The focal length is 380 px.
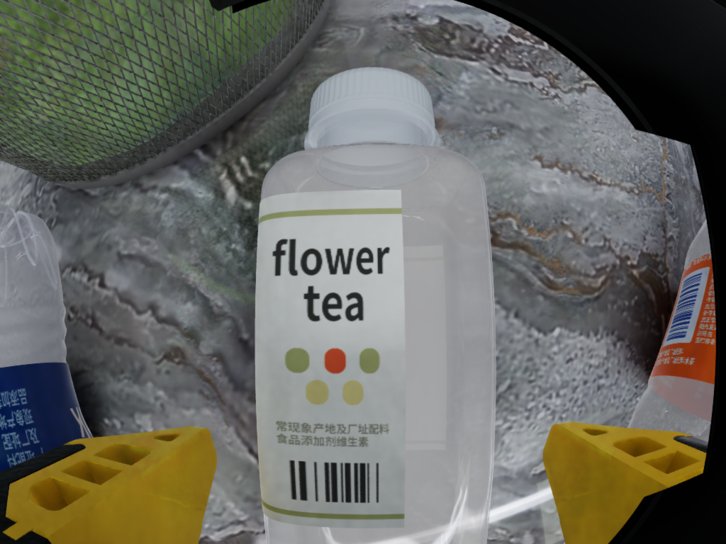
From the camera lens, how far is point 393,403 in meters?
0.07

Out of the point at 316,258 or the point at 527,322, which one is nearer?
the point at 316,258

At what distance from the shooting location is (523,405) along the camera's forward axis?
0.13m

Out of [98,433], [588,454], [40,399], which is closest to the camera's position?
[588,454]

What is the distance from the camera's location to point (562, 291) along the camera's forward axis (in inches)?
5.29

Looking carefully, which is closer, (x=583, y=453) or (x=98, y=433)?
(x=583, y=453)

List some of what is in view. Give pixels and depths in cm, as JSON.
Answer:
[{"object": "clear plastic bottle", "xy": [366, 343], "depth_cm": 7.6}, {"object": "mesh bin", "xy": [244, 93], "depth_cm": 14.7}]

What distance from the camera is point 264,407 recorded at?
3.03 inches

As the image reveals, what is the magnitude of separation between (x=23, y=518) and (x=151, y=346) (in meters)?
0.11

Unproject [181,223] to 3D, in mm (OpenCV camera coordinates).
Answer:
(-75, -20, 143)

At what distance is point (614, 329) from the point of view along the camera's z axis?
13.1 centimetres

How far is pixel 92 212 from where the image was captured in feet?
0.48

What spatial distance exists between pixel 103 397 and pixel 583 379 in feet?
0.66

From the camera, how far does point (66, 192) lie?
14.8 centimetres

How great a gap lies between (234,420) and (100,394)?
67mm

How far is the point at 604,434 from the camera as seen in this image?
0.07 m

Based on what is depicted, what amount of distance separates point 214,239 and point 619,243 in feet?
0.55

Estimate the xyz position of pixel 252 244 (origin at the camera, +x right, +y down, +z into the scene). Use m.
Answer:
(-0.042, -0.011, 0.140)
